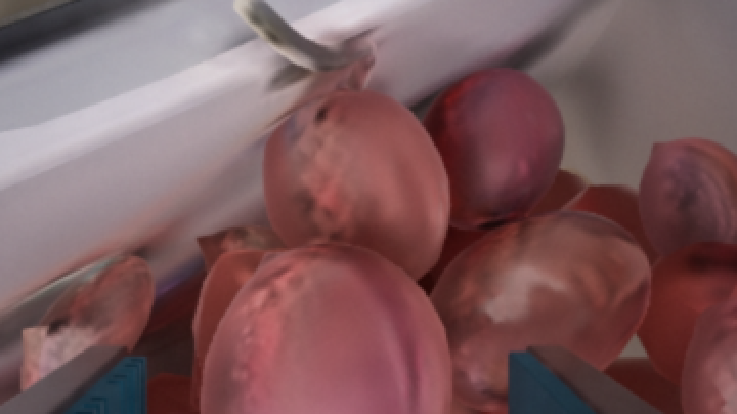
The depth of the point at (x=222, y=150) is 0.180m.
The depth of the point at (x=592, y=48) is 0.246m.
The depth of the point at (x=676, y=126) is 0.235m.
The depth of the point at (x=428, y=351) is 0.164m.
The depth of the point at (x=392, y=298) is 0.162m.
The depth of the point at (x=572, y=44) is 0.235m.
The 3D distance between the point at (x=392, y=298) and the point at (x=572, y=44) comes to 0.098m.
From the viewpoint of this photo, the point at (x=600, y=290) is 0.189m away.
